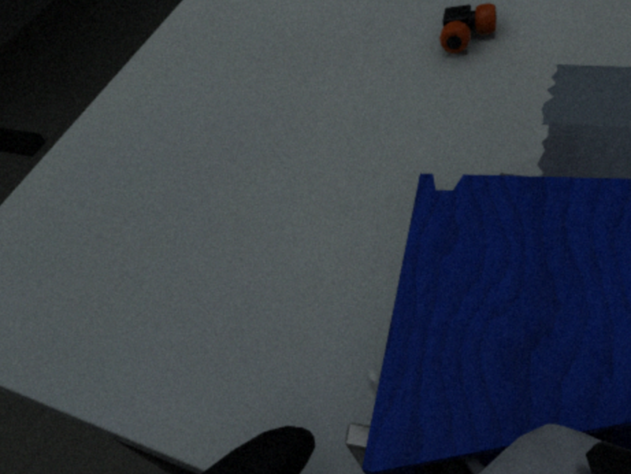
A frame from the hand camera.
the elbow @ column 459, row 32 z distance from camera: 32.5 centimetres.
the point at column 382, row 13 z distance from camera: 38.8 centimetres.
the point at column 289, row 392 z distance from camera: 23.0 centimetres.
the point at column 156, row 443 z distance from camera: 23.1 centimetres.
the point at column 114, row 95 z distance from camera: 40.6 centimetres.
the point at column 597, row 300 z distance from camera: 14.5 centimetres.
